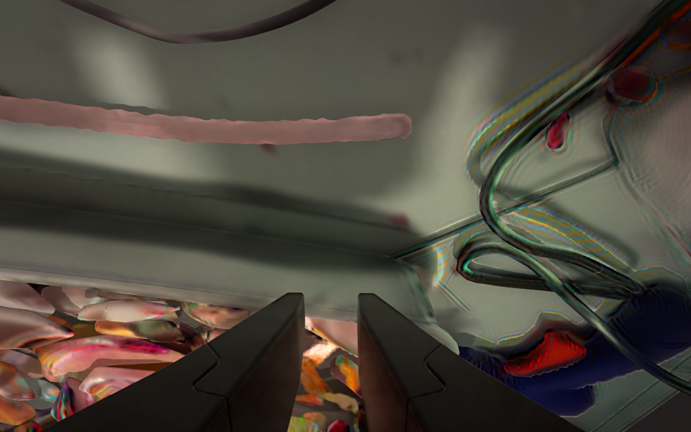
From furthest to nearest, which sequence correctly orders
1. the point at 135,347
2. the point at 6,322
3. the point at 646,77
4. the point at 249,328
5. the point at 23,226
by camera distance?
the point at 135,347 → the point at 6,322 → the point at 23,226 → the point at 646,77 → the point at 249,328

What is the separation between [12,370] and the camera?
213 millimetres

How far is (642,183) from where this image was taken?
147 mm

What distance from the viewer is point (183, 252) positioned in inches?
6.59

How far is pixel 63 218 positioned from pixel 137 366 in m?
0.116

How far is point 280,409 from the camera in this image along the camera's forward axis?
86mm

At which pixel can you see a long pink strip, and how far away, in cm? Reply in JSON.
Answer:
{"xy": [206, 131], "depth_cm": 14.7}

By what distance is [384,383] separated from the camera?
7.2 centimetres

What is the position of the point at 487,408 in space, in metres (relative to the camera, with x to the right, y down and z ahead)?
(0.017, 0.023, 0.055)

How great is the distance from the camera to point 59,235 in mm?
161

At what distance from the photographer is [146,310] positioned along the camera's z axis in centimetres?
18.8

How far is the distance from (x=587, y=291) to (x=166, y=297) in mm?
179

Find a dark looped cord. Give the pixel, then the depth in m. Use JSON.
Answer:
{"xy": [557, 106], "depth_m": 0.141}

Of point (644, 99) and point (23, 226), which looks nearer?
point (644, 99)

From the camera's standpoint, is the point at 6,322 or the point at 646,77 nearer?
the point at 646,77

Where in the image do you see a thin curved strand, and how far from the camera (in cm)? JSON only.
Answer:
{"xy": [279, 22], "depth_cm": 12.9}

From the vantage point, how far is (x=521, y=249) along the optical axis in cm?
16.6

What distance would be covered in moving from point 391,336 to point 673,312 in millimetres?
176

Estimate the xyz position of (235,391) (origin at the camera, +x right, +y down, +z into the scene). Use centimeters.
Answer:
(-1.4, 2.3, 6.1)

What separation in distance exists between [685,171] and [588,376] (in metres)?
0.139
